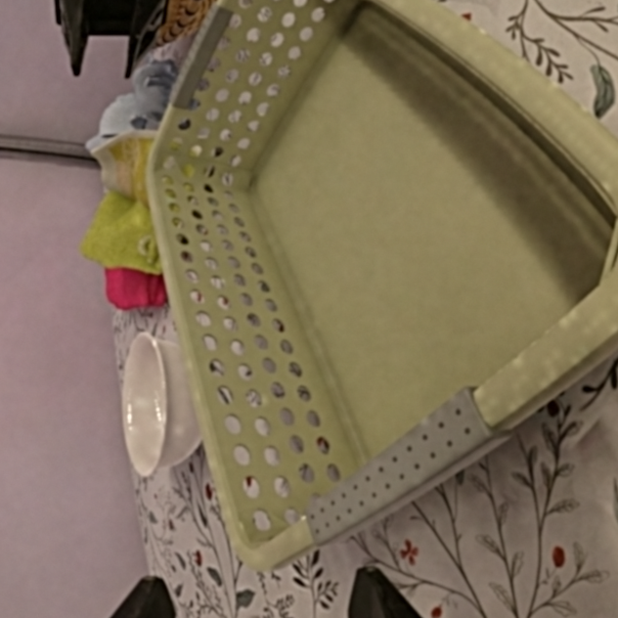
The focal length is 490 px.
How much farther away does point (x=154, y=391) sit than the green plastic basket near (x=475, y=236)? A rough figure will do.
by 23 cm

distance from point (x=187, y=37) to the green plastic basket near (x=475, y=236)? A rough figure will do.
It comes to 53 cm.

How much distance separates the camera from point (x=474, y=98)? A rough figure will do.
21 cm or so.

Please determine whether point (x=392, y=213) is closer to the camera than point (x=187, y=37). Return a boolean.
true

What's the distance to point (x=227, y=398) from the camera position? A rough figure will do.
I'd say 38 cm.

Please verify whether the lens is less than 40 cm from point (x=477, y=287). Return a boolean.
true

